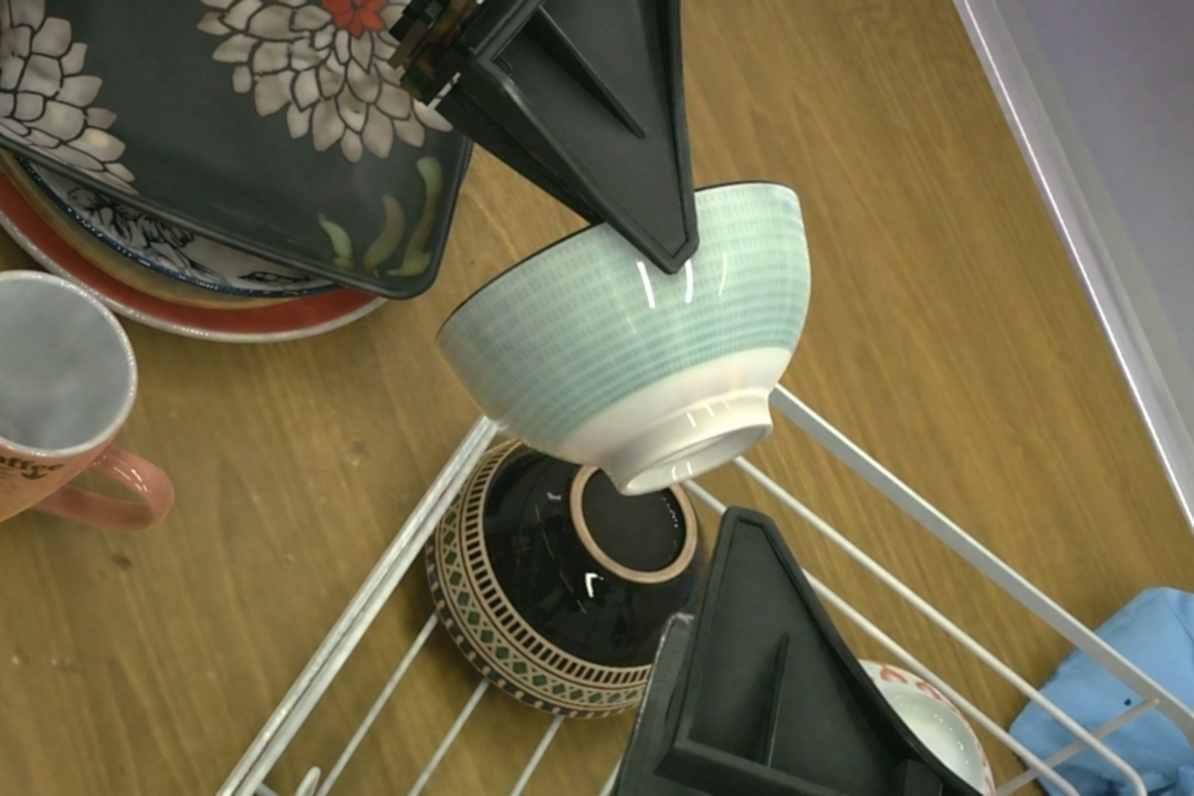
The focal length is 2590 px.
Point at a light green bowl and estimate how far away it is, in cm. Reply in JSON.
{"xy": [688, 402], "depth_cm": 71.3}
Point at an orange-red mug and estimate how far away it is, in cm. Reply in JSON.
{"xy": [37, 390], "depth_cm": 92.9}
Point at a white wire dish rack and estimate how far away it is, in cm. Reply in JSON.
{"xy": [939, 523], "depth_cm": 96.7}
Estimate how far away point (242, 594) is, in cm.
96.5
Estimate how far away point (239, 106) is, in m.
1.000
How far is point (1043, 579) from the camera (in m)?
1.135
